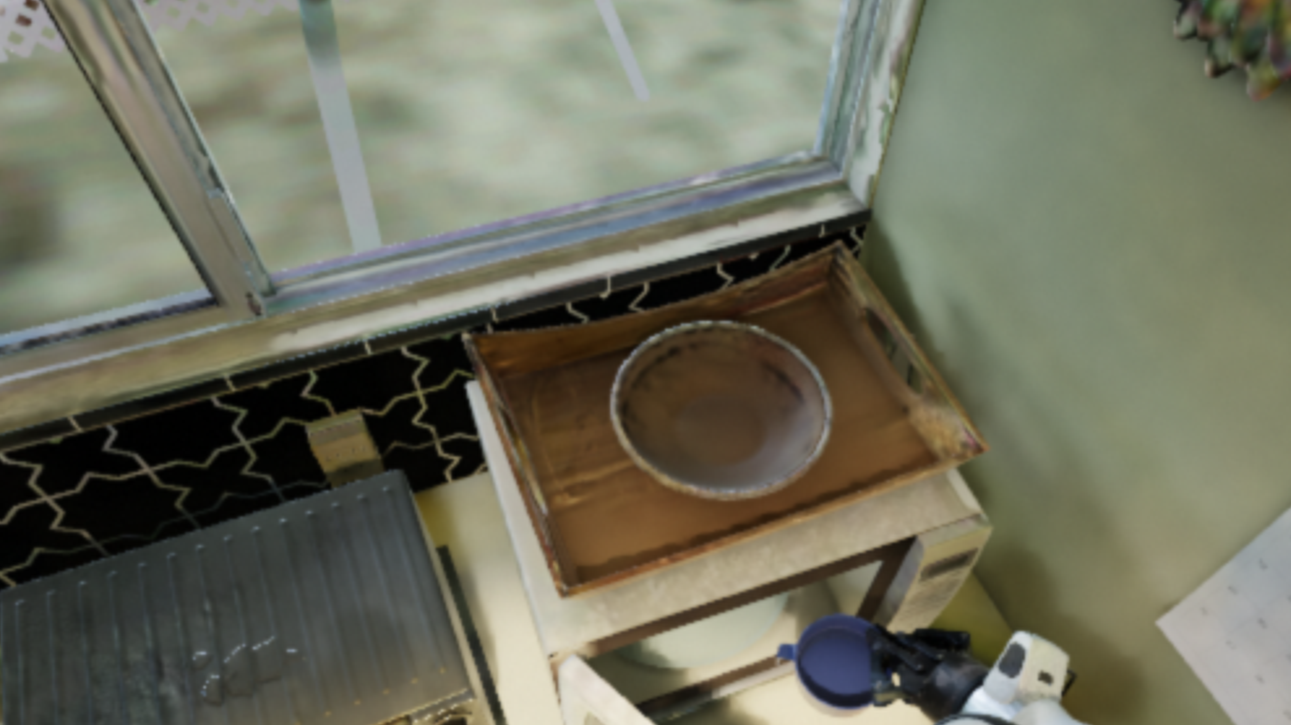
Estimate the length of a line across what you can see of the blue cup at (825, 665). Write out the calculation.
Real span ~ 10.8 cm
Edges: (822, 713), (829, 615)
Span in pixels = sqrt((829 - 822)**2 + (713 - 615)**2) = 98 px
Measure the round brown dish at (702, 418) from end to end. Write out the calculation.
Real span ~ 25.0 cm
Edges: (610, 410), (831, 410)
Span in pixels = 831 - 610 = 221 px
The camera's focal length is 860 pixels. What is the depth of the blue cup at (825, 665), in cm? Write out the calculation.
Depth = focal length * real span / span in pixels = 860 * 10.8 / 98 = 94.8 cm
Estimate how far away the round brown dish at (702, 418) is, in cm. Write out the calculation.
Depth = focal length * real span / span in pixels = 860 * 25.0 / 221 = 97.3 cm
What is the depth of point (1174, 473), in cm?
87.3
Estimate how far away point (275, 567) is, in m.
0.935
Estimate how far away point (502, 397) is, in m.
0.985
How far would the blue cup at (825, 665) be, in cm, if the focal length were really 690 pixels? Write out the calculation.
Depth = focal length * real span / span in pixels = 690 * 10.8 / 98 = 76.0 cm
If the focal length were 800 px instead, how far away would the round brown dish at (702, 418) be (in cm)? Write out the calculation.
Depth = focal length * real span / span in pixels = 800 * 25.0 / 221 = 90.5 cm
